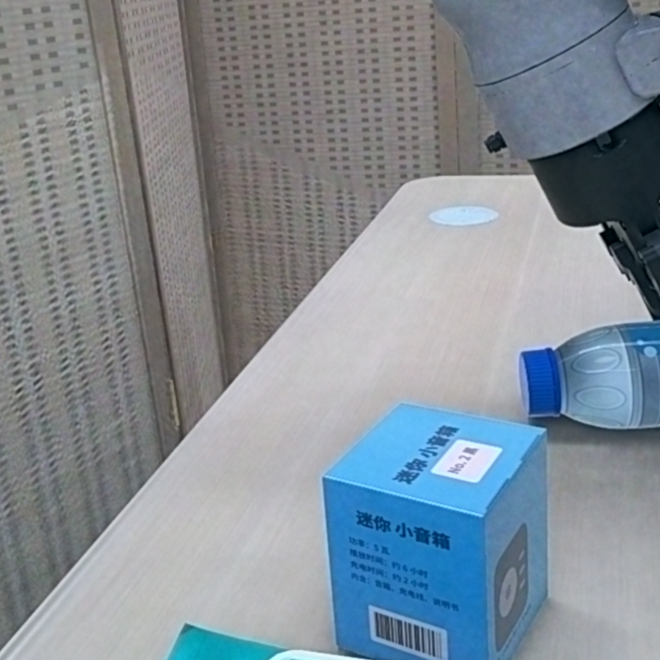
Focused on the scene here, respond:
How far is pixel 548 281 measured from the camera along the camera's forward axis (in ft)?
2.586

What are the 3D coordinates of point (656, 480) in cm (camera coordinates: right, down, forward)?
(17.5, 8.0, 49.2)

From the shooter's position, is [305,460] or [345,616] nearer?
[345,616]

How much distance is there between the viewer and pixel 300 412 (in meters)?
0.594

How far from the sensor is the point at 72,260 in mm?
1113

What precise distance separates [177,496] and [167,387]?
2.516 ft

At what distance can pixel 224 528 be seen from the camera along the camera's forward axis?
0.480m

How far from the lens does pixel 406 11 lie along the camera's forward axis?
1.489 metres

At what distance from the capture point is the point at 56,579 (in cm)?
119.6

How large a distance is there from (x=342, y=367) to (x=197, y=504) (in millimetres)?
186

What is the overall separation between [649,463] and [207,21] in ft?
4.272

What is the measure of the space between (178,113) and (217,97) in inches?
5.96

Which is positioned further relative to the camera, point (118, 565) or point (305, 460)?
point (305, 460)

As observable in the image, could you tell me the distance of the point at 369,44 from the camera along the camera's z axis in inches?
60.04

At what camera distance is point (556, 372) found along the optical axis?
0.529m

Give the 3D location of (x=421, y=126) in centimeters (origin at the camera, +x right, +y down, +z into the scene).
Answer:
(16.0, -35.5, 155.8)

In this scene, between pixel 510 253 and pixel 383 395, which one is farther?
pixel 510 253
